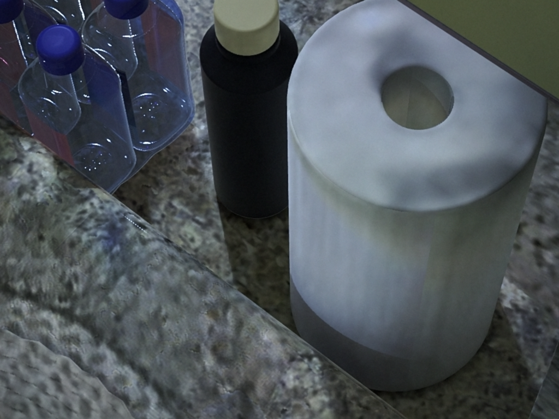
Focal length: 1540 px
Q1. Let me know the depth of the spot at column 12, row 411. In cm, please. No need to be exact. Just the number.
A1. 98

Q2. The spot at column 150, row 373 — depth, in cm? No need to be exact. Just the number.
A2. 99

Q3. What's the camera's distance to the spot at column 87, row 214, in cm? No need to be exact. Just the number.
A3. 105

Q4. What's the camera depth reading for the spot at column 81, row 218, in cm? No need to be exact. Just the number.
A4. 105

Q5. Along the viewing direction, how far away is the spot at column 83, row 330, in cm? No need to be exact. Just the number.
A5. 101

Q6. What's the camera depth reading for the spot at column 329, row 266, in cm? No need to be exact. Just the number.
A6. 96

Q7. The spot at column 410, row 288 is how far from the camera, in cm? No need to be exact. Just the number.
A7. 94

